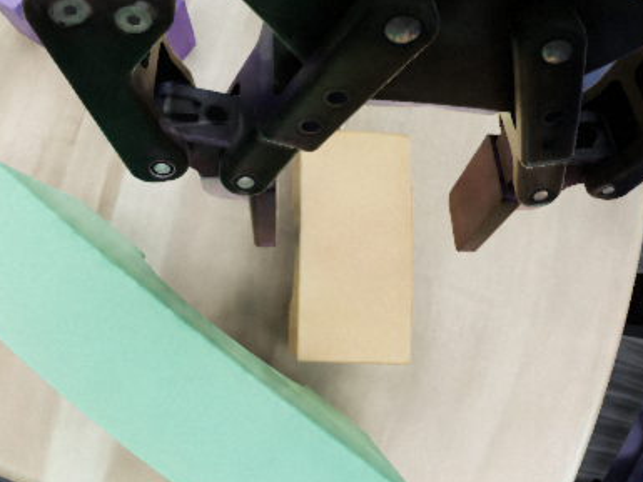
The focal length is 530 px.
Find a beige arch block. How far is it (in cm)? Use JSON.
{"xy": [361, 210], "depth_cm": 16.4}
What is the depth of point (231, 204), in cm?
20.4
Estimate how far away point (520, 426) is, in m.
0.21
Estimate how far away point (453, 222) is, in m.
0.16
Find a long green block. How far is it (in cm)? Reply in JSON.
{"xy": [14, 281], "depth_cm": 12.8}
